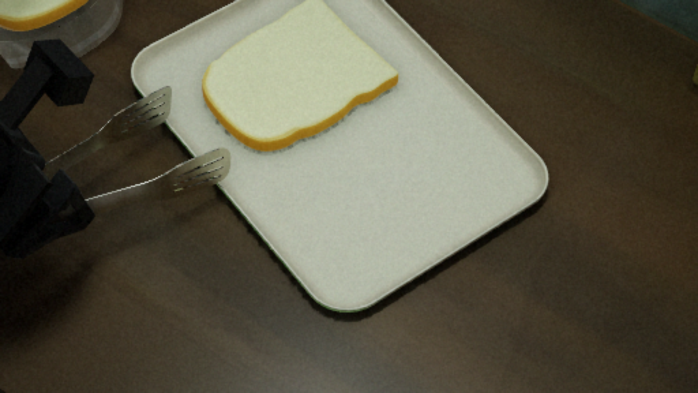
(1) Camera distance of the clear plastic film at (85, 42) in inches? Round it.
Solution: Approx. 50 inches.
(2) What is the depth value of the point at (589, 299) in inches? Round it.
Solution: Approx. 45 inches.
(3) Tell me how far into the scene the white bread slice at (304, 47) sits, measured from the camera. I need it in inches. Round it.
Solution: Approx. 50 inches.
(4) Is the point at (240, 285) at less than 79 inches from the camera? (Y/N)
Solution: Y.
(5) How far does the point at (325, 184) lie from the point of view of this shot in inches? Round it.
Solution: Approx. 47 inches.
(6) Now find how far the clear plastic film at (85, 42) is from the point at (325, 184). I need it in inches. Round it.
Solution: Approx. 10 inches.
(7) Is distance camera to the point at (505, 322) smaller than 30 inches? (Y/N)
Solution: N.
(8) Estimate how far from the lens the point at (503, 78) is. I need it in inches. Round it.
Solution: Approx. 50 inches.
